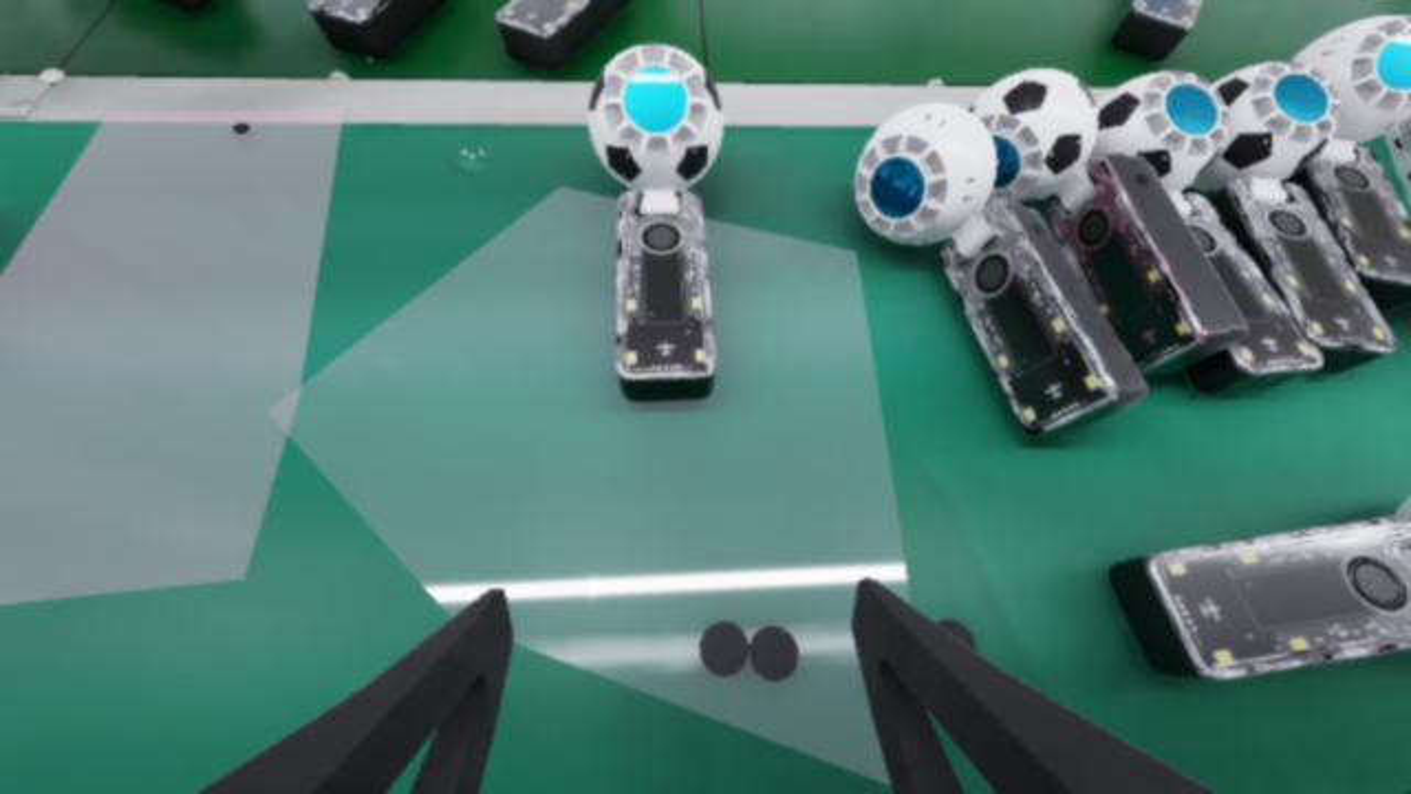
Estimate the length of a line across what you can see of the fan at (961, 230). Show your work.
True span ≈ 16.1 cm
Opposite edges: (890, 118), (1085, 427)
Apparent span = √((1085 - 890)² + (427 - 118)²) = 365 px
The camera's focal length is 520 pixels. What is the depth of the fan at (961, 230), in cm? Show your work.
Distance from the camera = focal length · true span / apparent span = 520 · 16.1 / 365 = 22.9 cm
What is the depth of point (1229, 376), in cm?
23.2
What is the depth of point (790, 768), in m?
0.176
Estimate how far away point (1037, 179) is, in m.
0.265
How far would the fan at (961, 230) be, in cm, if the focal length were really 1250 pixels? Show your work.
Distance from the camera = focal length · true span / apparent span = 1250 · 16.1 / 365 = 55.1 cm
